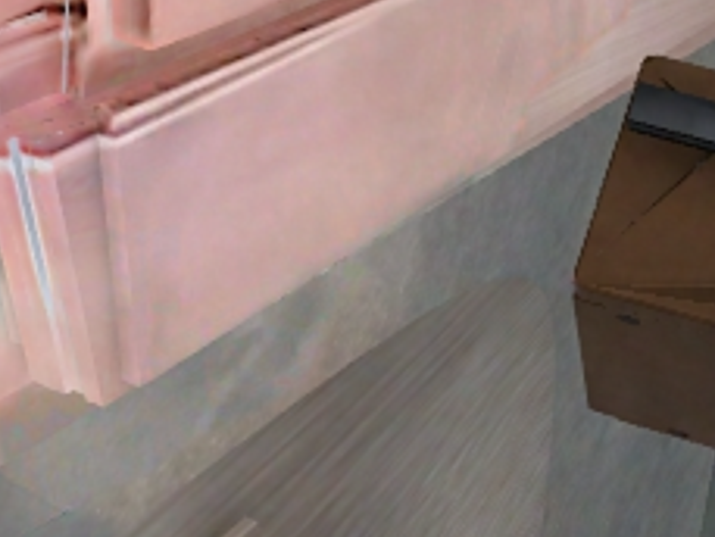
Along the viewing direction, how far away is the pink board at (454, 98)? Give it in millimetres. 1908 mm.
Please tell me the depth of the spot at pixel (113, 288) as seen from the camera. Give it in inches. 59.5 in.
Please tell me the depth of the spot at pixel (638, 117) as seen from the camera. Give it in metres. 0.312 m.
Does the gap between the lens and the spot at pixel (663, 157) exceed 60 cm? No.
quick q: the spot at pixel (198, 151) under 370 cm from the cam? Yes.
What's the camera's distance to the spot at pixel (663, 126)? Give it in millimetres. 311 mm.
